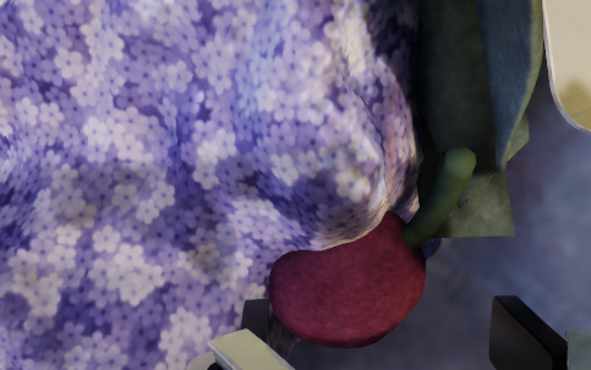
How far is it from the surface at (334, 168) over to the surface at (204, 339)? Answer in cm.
approx. 8.0 centimetres

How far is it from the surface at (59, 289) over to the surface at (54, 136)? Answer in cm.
approx. 5.5 centimetres

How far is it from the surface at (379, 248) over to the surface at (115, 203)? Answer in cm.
approx. 9.2 centimetres

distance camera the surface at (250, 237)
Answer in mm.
approx. 184 millimetres

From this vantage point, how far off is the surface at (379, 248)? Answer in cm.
approx. 17.8 centimetres

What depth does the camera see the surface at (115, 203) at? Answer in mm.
approx. 188 millimetres

